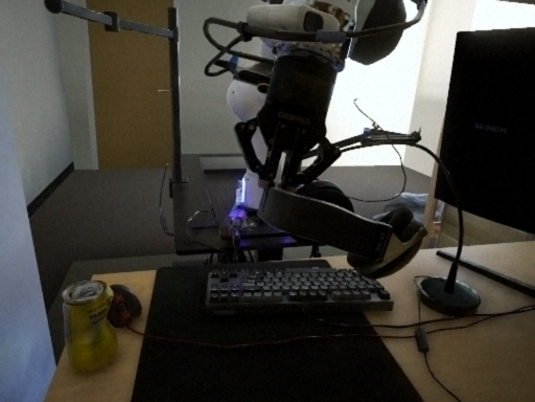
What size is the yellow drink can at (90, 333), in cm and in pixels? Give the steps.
True size ≈ 12.9 cm
Edges: (85, 280), (94, 369)
Size in the image = √((94 − 85)² + (369 − 280)²) = 89 px
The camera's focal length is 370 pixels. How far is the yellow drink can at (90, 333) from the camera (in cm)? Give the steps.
Distance = focal length × true size / size in the image = 370 × 12.9 / 89 = 53.6 cm
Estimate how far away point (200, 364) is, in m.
0.561
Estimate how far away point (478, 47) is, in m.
0.816
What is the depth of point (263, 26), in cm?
35.9
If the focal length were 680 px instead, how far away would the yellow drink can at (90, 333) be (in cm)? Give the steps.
Distance = focal length × true size / size in the image = 680 × 12.9 / 89 = 98.6 cm
